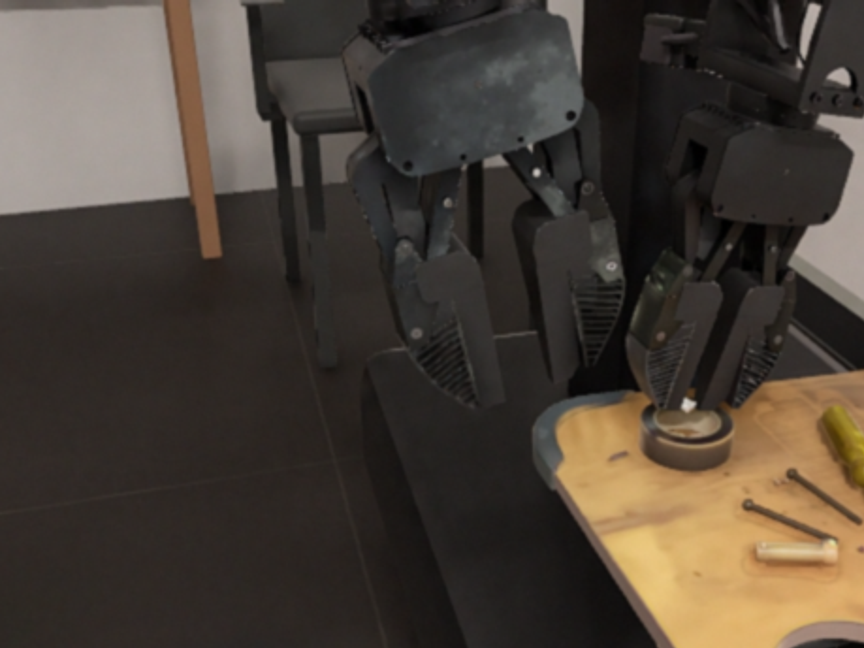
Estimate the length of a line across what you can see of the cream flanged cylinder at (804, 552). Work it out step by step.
True span ≈ 4.1 cm
Endpoints: (753, 552), (837, 552)
Span in pixels = 837 − 753 = 84 px
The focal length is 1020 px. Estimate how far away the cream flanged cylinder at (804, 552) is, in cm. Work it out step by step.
Depth = focal length × true span ÷ span in pixels = 1020 × 4.1 ÷ 84 = 49.8 cm
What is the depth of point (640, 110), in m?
0.87
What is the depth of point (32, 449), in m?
1.51
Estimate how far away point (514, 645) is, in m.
0.80
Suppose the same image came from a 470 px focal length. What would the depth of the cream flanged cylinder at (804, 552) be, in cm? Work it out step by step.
Depth = focal length × true span ÷ span in pixels = 470 × 4.1 ÷ 84 = 22.9 cm
